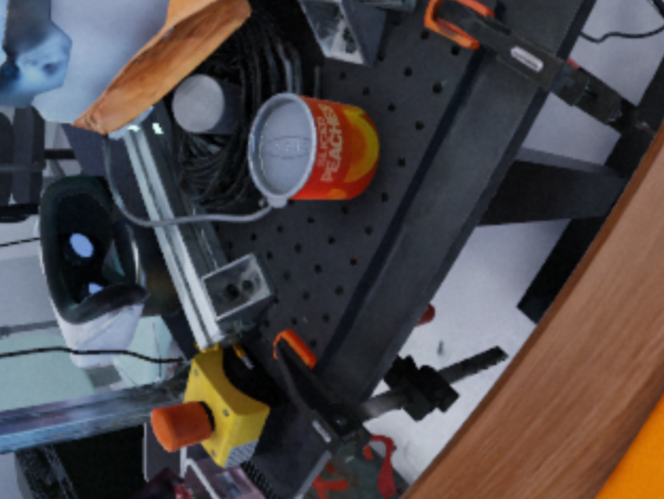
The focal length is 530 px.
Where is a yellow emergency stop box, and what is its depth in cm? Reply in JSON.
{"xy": [232, 410], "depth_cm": 39.6}
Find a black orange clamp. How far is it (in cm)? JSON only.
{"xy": [342, 419], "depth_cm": 34.5}
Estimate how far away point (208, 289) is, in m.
0.42
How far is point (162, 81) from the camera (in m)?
0.35
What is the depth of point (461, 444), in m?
0.31
